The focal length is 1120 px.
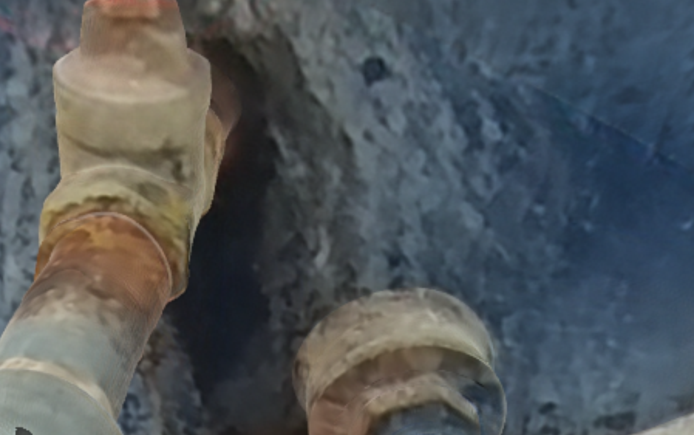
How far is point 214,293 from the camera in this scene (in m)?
0.34

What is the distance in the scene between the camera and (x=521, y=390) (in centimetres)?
37.7

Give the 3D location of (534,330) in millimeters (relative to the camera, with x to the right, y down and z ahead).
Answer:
(61, 37, 364)

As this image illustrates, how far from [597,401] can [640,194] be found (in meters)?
0.08

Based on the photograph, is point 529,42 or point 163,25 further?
point 529,42

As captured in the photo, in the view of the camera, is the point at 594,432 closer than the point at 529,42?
No

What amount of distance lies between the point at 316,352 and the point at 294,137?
0.07 metres

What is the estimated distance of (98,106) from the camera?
23.8 cm

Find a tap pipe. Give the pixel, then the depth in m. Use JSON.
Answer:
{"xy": [53, 375], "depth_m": 0.182}

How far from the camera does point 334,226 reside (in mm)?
332

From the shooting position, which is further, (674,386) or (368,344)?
(674,386)

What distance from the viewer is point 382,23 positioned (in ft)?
0.99

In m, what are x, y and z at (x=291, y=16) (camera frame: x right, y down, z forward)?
(-0.015, -0.053, 0.300)

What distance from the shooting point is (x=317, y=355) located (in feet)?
1.14

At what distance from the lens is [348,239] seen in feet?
1.10

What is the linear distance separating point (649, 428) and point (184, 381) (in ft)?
0.57

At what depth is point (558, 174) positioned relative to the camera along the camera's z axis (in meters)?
0.34
